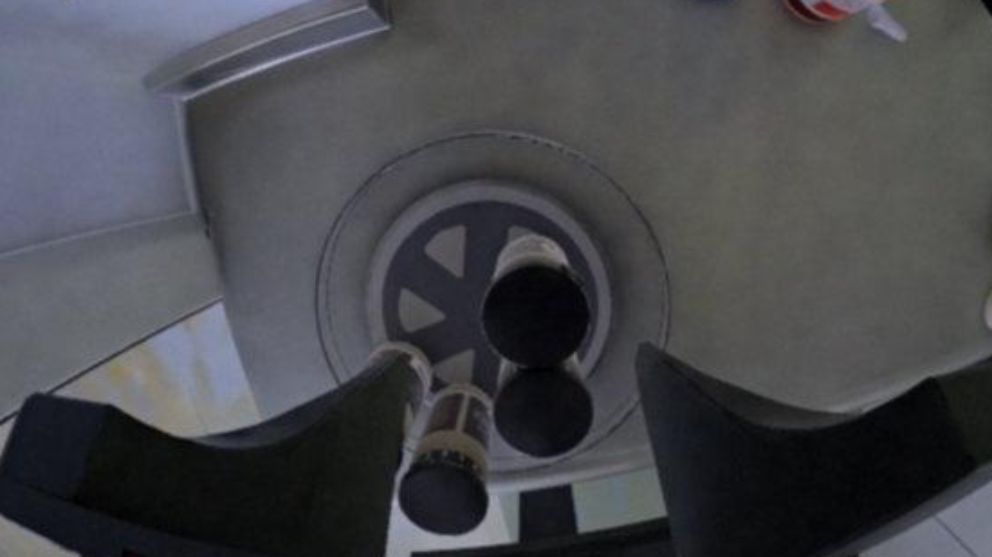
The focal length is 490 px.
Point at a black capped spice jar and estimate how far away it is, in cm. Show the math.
Pixel: (471, 428)
Edges: (425, 420), (492, 439)
Apparent size = √((492 − 425)² + (439 − 420)²) = 70 px
True size ≈ 3.8 cm
Distance = focal length × true size / apparent size = 490 × 3.8 / 70 = 26.6 cm
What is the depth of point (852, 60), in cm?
27.5
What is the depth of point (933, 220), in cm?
30.3
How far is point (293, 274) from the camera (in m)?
0.296
